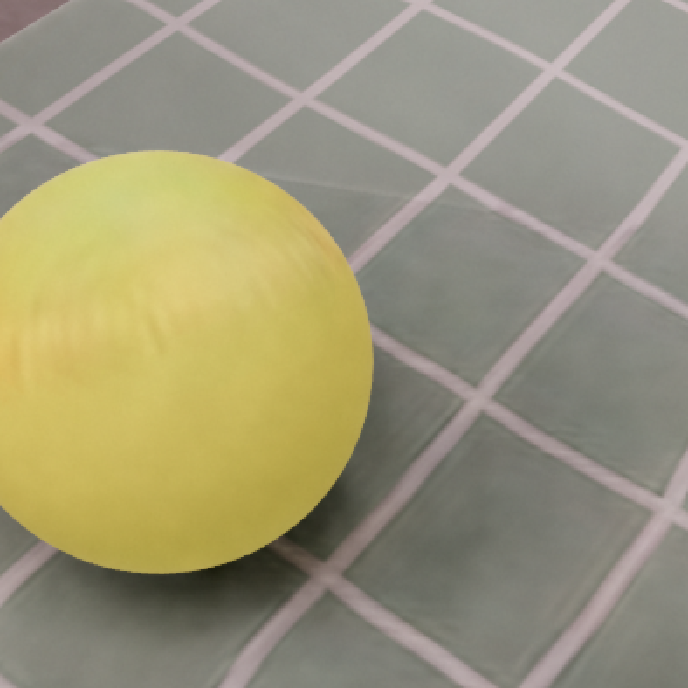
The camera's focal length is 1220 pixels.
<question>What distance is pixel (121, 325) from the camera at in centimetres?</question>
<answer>about 15.3 centimetres</answer>
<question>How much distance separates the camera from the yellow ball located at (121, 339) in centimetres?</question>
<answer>about 15.3 centimetres</answer>
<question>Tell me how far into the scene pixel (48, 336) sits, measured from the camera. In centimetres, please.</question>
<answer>about 15.4 centimetres</answer>
